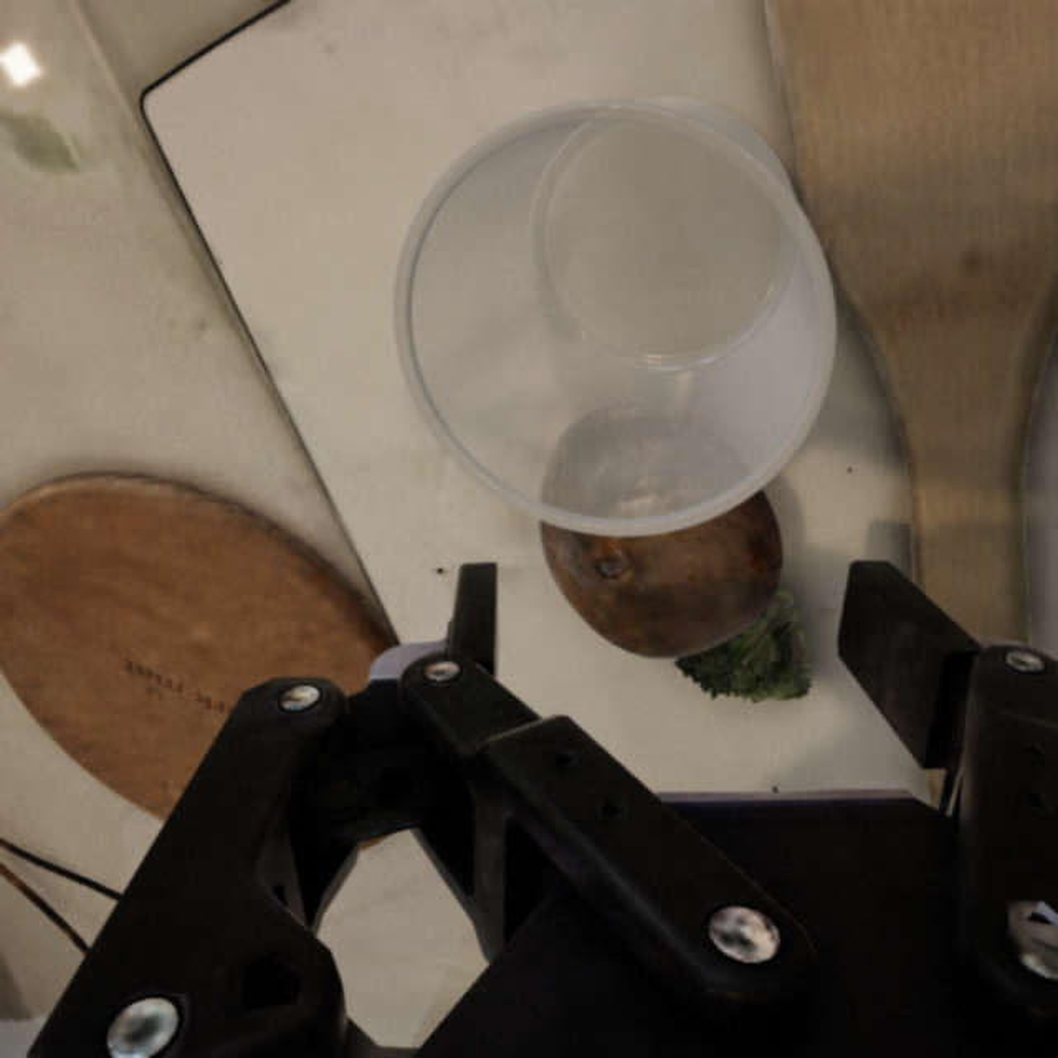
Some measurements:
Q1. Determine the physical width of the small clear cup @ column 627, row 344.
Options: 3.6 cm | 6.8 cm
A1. 6.8 cm

